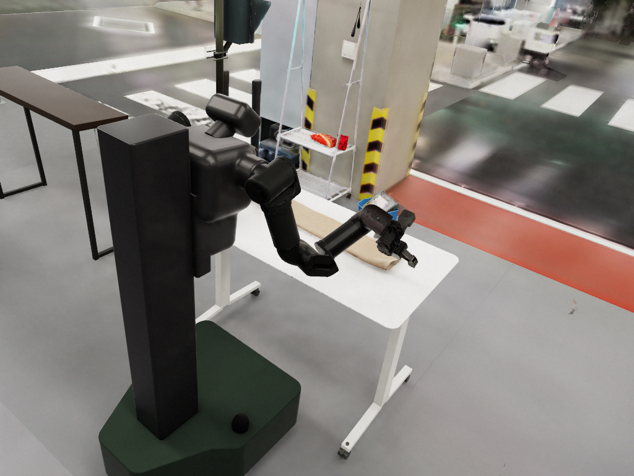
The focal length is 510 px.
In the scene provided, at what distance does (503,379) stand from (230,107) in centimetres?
205.3

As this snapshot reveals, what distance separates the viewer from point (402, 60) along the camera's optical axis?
3.744 m

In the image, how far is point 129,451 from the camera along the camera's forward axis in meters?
1.755

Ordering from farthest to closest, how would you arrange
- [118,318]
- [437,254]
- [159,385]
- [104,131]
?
[118,318], [437,254], [159,385], [104,131]

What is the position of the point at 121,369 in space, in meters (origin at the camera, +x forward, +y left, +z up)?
(2.456, 0.951, -0.638)

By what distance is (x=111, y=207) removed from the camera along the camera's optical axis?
136.9cm

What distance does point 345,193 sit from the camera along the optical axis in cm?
416.3

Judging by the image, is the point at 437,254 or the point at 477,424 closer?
the point at 437,254

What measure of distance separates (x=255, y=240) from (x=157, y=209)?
783mm

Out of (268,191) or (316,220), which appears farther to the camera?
(316,220)

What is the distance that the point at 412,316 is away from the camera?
3028 millimetres

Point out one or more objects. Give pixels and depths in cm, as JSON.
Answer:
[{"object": "rack", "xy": [314, 181], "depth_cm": 428.1}]

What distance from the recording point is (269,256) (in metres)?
2.010

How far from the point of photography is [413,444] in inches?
89.32

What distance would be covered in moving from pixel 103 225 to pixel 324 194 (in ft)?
5.471

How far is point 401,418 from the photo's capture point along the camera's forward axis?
2384 millimetres

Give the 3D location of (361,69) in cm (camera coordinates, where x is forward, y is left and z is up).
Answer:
(377.4, -33.0, 125.8)

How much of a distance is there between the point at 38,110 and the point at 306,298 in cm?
187.9
